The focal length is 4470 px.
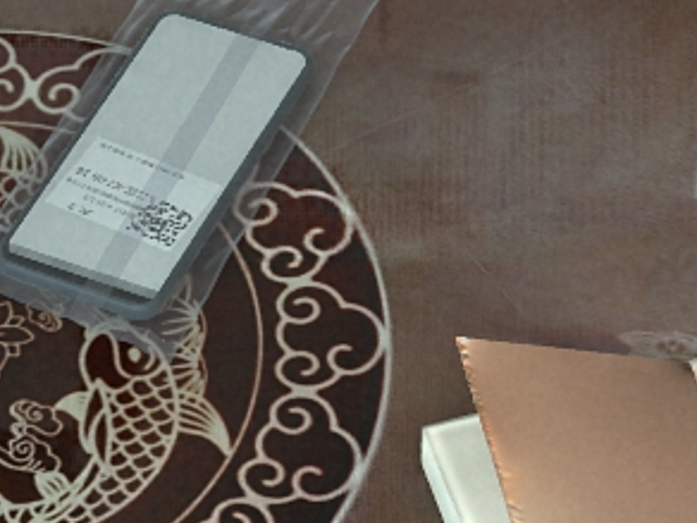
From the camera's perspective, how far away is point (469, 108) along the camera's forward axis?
1.93 meters

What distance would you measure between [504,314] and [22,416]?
0.20 metres

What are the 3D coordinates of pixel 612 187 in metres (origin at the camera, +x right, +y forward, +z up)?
(0.112, 1.898, 0.031)

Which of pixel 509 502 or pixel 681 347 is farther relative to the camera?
pixel 681 347

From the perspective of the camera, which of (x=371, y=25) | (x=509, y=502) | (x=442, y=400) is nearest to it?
(x=509, y=502)

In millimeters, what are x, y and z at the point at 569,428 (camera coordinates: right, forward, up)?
(85, 1732, -65)

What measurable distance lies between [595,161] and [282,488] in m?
0.23

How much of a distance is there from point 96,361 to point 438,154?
186mm

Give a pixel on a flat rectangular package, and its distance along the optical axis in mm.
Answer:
(170,120), 1908 mm

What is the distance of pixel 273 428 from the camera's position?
180.3 cm

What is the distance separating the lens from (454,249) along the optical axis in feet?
6.14

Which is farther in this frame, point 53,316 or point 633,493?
point 53,316

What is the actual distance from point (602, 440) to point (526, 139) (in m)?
0.22

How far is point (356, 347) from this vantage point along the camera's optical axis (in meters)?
1.83

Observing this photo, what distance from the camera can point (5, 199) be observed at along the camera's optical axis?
1892mm

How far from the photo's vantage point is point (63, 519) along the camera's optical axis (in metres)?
1.77

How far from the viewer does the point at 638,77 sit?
1.94 metres

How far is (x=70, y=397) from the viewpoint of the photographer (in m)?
1.81
